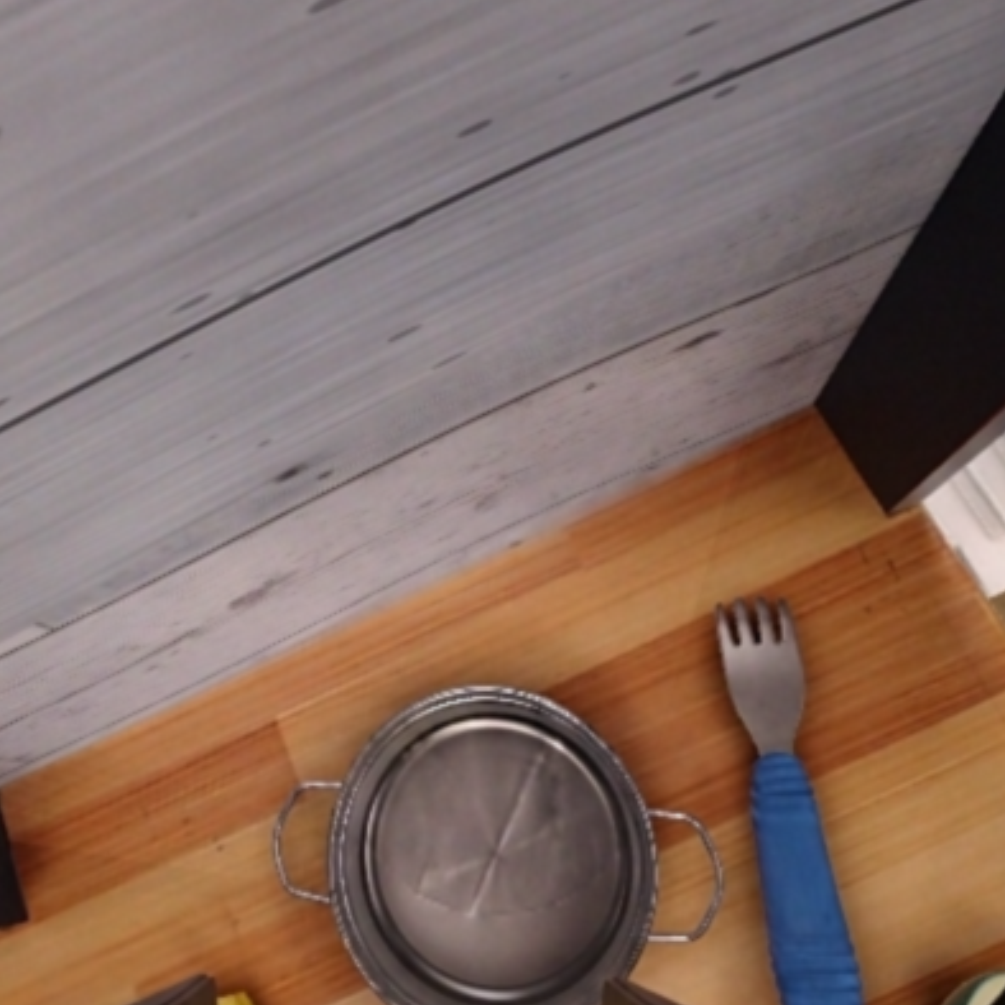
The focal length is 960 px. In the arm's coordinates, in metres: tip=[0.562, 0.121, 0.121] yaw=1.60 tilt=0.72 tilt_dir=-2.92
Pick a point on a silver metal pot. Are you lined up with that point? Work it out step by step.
Silver metal pot: pixel (462, 794)
Going straight down, the gripper lands at: (497, 888)
Gap right in the image ≈ -0.011 m
Gap up in the image ≈ 0.028 m
Image right, in the arm's axes = (cos(yaw), sin(yaw)) = (cos(1.60), sin(1.60)) = (-0.029, 1.000)
Image up, in the arm's axes = (-sin(yaw), cos(yaw)) = (-1.000, -0.029)
Move = gap right × image right + gap up × image up = -0.011 × (-0.029, 1.000) + 0.028 × (-1.000, -0.029) = (-0.028, -0.012) m
Target = tip + move = (0.562, 0.121) + (-0.028, -0.012) = (0.534, 0.109) m
Length of the move = √((-0.028)² + (-0.012)²) = 0.030 m
Lined up (within 0.02 m)? 0.030 ≥ 0.02, so no
